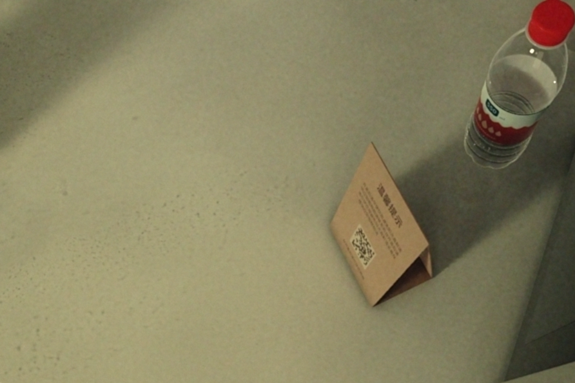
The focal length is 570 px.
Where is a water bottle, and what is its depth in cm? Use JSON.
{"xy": [497, 138], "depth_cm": 55.4}
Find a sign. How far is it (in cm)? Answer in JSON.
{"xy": [383, 249], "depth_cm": 51.2}
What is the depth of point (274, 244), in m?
0.604
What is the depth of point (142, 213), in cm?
62.2
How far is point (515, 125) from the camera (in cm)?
52.4
